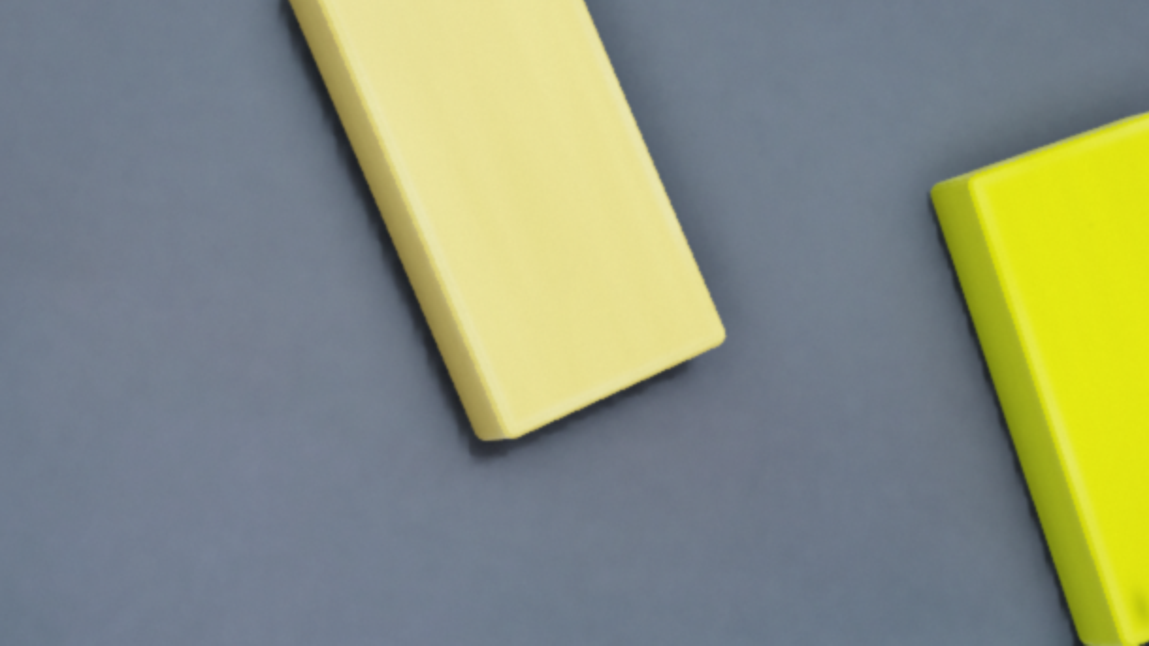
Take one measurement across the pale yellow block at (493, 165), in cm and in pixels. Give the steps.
Physical size ≈ 3.2 cm
Opposite edges: (380, 214), (629, 107)
Size in pixels = √((629 − 380)² + (214 − 107)²) = 271 px
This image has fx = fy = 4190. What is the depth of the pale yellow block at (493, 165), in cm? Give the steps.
Distance from the camera = focal length × physical size / size in pixels = 4190 × 3.2 / 271 = 49.5 cm
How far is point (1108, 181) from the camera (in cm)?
51.8
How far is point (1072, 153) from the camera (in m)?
0.517
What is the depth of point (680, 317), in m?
0.501
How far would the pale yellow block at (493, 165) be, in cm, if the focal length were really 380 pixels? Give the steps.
Distance from the camera = focal length × physical size / size in pixels = 380 × 3.2 / 271 = 4.5 cm
